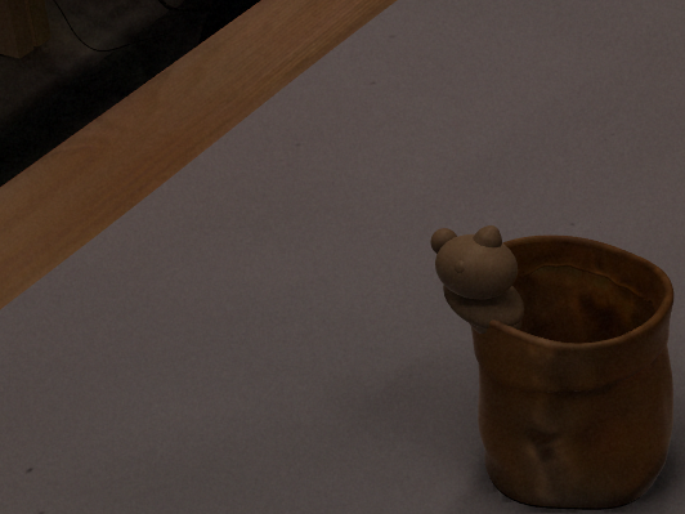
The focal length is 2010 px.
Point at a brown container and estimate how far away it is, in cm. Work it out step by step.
Position in the image: (567, 403)
Edge pixels: (551, 236), (551, 508)
Size in the image = 508 - 236 = 272 px
True size ≈ 10.1 cm
Depth = focal length * true size / size in the image = 2010 * 10.1 / 272 = 74.6 cm
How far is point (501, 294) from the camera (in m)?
0.714
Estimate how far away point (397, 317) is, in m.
0.845
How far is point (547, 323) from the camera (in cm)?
77.4
